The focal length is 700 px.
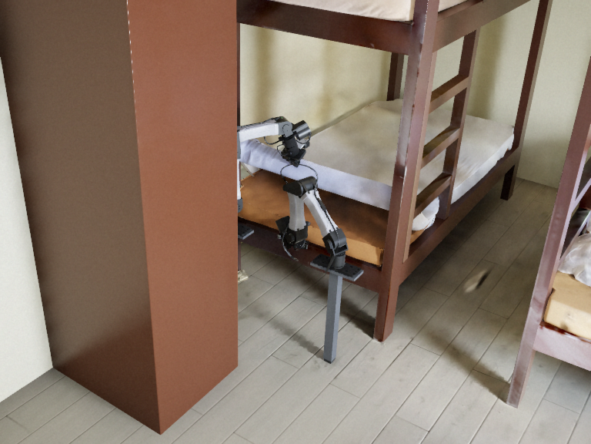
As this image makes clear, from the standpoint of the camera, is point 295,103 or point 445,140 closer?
point 445,140

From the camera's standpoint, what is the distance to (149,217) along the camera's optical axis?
229.0 centimetres

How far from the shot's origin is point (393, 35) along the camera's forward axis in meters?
2.641

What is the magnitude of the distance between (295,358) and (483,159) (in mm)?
1645

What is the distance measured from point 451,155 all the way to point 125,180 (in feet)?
5.715

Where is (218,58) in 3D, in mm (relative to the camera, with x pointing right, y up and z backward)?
(-257, 548, -2352)

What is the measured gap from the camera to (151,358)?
2.554 meters

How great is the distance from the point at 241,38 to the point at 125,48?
152.2cm

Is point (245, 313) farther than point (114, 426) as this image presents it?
Yes

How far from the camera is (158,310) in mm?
2478

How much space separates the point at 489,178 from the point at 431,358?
4.355 ft

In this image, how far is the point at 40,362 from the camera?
2.976 meters

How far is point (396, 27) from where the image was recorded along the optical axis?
8.599 ft

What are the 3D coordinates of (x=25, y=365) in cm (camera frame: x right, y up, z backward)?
(-112.0, -59.4, -290.8)

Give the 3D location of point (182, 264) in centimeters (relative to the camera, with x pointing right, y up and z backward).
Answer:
(-40.5, -15.1, -252.2)

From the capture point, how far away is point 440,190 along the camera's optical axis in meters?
3.340

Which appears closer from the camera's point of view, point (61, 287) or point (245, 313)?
point (61, 287)

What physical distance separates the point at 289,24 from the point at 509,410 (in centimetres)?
183.3

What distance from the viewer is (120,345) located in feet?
8.694

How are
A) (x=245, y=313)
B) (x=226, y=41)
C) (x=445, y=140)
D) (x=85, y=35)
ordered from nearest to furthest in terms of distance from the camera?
(x=85, y=35)
(x=226, y=41)
(x=445, y=140)
(x=245, y=313)

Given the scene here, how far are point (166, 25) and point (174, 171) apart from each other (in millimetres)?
478

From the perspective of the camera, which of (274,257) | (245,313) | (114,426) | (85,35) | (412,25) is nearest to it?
(85,35)

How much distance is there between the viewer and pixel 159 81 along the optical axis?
2141 mm
